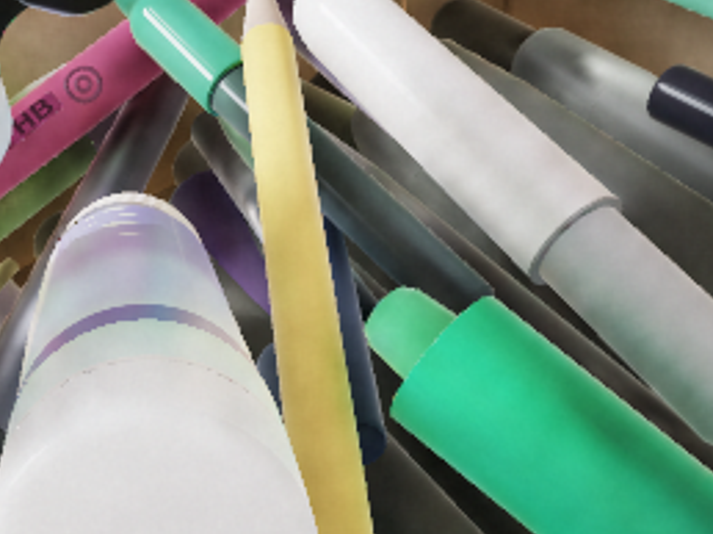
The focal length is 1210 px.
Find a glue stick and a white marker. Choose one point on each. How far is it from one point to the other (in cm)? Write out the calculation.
Glue stick: at (114, 275), depth ≈ 11.1 cm
White marker: at (692, 372), depth ≈ 11.8 cm
Offset in the image plane ≈ 5.7 cm
Depth offset = 11.8 - 11.1 = 0.7 cm
Distance = sqrt(offset in the image plane^2 + depth offset^2) = sqrt(5.7^2 + 0.7^2) = 5.7 cm
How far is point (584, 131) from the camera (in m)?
0.18
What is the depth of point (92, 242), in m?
0.13
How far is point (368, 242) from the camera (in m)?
0.15
